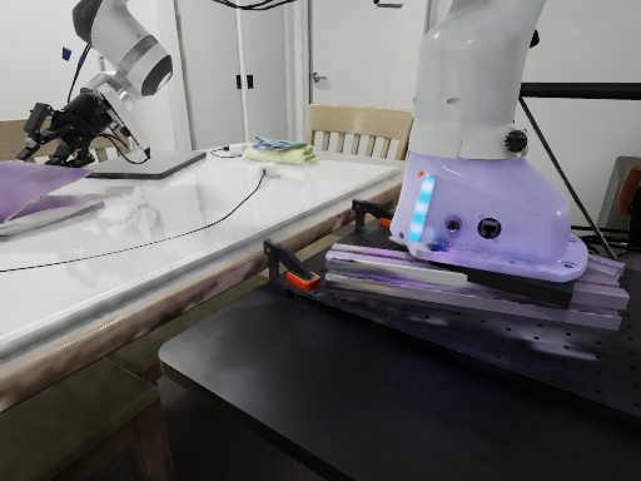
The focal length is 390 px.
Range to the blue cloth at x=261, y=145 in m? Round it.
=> 1.14 metres.
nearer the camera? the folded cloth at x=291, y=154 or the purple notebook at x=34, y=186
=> The purple notebook.
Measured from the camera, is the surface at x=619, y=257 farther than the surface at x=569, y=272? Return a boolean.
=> True
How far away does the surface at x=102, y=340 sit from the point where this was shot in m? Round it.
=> 0.37 metres.
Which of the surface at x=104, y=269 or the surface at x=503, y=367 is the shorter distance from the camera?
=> The surface at x=503, y=367.
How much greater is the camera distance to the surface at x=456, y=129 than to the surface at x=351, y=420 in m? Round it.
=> 0.09 metres.
